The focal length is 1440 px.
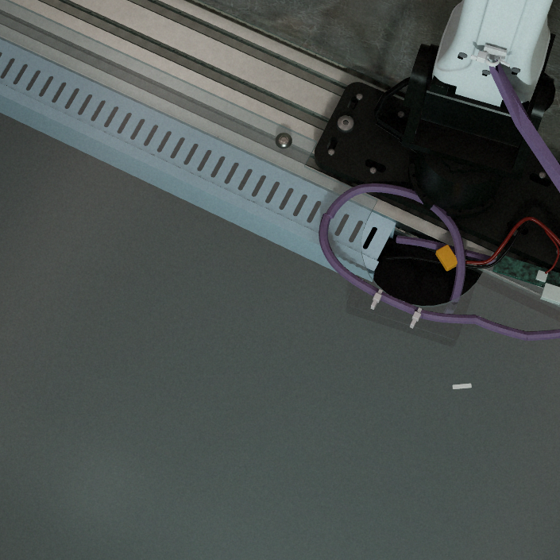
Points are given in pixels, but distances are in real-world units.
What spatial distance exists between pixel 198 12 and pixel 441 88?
26.8cm

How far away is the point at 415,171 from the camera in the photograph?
1030 millimetres

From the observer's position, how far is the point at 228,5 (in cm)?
109.4

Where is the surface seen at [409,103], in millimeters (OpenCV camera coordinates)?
(85, -115, 952)

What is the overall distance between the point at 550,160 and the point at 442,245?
16.0cm

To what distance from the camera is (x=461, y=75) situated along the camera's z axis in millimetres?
883

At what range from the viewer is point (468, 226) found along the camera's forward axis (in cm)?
102.9

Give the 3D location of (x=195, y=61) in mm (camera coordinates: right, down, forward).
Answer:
(-64, -165, 1092)

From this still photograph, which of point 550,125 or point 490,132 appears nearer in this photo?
point 490,132

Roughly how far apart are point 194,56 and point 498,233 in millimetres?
263

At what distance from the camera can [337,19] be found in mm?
1089

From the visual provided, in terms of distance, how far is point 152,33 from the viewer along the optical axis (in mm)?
1091

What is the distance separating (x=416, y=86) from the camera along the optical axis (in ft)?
3.091

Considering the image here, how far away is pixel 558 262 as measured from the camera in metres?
1.021

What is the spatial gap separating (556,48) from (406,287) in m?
0.210

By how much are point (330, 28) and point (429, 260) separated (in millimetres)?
195

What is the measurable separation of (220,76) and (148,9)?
0.076 metres

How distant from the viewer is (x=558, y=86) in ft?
3.515

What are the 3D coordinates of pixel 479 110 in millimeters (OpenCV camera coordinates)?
(124, -105, 910)
